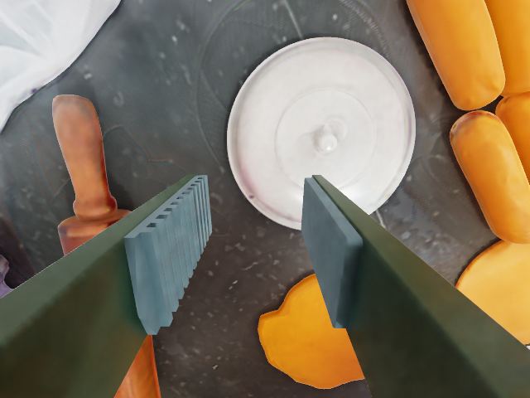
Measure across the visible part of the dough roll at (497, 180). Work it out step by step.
Physical size ~ 12.1 cm
Edges: (468, 112), (526, 244)
Size in pixels = sqrt((526 - 468)**2 + (244 - 112)**2) = 144 px
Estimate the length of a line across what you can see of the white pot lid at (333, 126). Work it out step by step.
Physical size ~ 15.8 cm
Edges: (227, 151), (413, 109)
Size in pixels = sqrt((413 - 227)**2 + (151 - 109)**2) = 191 px
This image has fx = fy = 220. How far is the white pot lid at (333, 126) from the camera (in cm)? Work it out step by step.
Depth = focal length * physical size / size in pixels = 220 * 15.8 / 191 = 18.2 cm
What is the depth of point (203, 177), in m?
0.08
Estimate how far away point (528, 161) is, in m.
0.17
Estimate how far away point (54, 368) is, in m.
0.03
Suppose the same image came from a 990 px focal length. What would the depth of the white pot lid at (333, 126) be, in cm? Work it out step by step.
Depth = focal length * physical size / size in pixels = 990 * 15.8 / 191 = 81.9 cm
